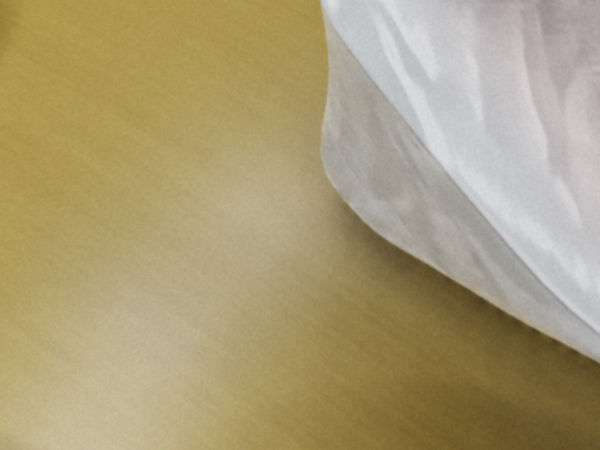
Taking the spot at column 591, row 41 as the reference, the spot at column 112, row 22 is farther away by 2.3 in.
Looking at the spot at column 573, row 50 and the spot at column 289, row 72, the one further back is the spot at column 289, row 72.
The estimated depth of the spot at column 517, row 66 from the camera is 10.3 in.
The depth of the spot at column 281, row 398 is 11.6 in.
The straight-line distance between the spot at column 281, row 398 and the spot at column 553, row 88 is 5.7 in.
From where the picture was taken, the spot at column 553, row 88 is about 10.7 in away.
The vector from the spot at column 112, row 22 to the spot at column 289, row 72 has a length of 3.1 in.
